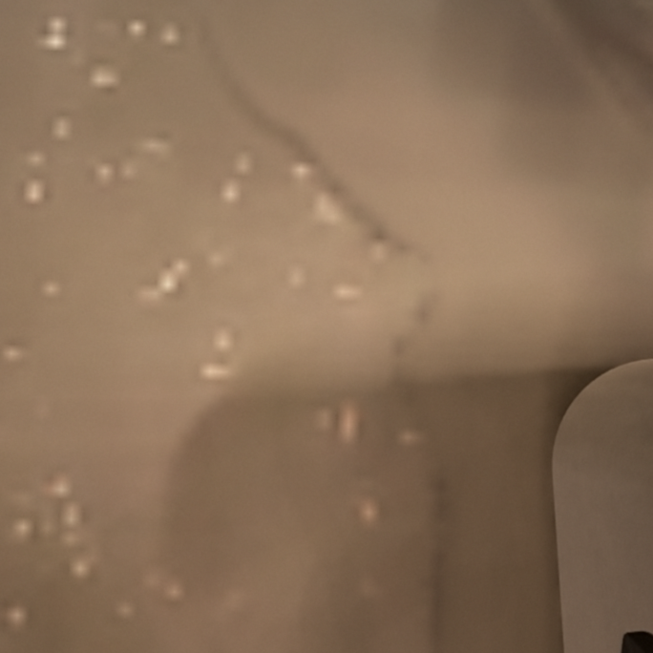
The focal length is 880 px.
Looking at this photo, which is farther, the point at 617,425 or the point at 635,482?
the point at 617,425

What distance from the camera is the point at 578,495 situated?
36.5cm

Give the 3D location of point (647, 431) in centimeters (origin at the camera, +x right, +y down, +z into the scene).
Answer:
(10.9, 3.6, 29.9)

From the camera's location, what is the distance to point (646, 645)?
100 millimetres

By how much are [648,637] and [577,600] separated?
29.1cm

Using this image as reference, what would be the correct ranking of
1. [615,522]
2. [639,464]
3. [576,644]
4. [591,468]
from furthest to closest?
[576,644]
[591,468]
[615,522]
[639,464]

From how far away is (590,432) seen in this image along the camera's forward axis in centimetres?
35.8

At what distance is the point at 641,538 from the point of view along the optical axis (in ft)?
0.965

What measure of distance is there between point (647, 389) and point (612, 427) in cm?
2.0

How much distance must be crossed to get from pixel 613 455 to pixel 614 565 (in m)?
0.040

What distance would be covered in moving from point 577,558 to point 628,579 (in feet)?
0.208

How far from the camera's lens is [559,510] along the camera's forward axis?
0.395 meters

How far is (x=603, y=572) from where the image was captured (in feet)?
1.101

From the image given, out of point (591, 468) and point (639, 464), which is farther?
point (591, 468)

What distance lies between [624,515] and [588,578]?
0.193 feet

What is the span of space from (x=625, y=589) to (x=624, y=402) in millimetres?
70

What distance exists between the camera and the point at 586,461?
0.354m

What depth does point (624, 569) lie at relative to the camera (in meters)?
0.312

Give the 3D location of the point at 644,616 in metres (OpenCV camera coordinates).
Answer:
(0.106, 0.097, 0.294)

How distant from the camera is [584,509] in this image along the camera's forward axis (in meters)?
0.357

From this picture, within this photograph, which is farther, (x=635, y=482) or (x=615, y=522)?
(x=615, y=522)

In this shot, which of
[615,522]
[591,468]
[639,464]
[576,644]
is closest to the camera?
[639,464]

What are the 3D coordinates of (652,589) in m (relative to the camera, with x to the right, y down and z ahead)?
(0.106, 0.085, 0.286)
